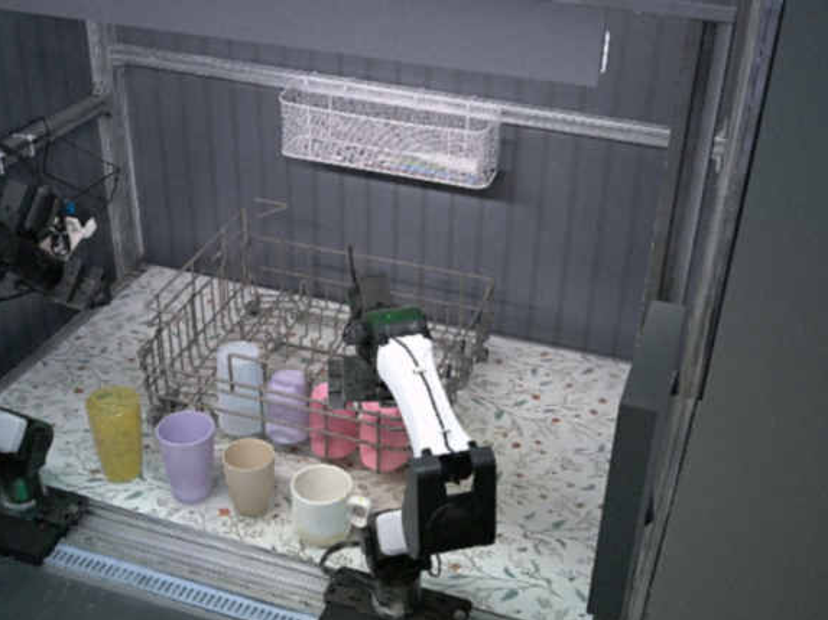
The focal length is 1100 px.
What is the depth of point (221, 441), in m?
1.851
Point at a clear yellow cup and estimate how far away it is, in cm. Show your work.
Location: (113, 409)
Edges: (112, 386), (117, 482)
Size in the image = √((117 − 112)² + (482 − 386)²) = 96 px
Actual size ≈ 15.4 cm
Distance = focal length × actual size / size in the image = 1100 × 15.4 / 96 = 176.5 cm
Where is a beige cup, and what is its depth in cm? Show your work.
Location: (256, 458)
Edges: (248, 438), (248, 517)
Size in the image = 517 − 438 = 79 px
Actual size ≈ 12.0 cm
Distance = focal length × actual size / size in the image = 1100 × 12.0 / 79 = 167.1 cm
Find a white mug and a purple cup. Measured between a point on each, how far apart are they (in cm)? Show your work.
White mug: pixel (321, 490), depth ≈ 167.4 cm
Purple cup: pixel (192, 461), depth ≈ 165.6 cm
Offset across the image ≈ 19.8 cm
Depth offset = 167.4 − 165.6 = 1.8 cm
Total distance = √(offset across the image² + depth offset²) = √(19.8² + 1.8²) = 19.9 cm
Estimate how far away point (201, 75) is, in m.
2.131
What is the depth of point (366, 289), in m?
1.391
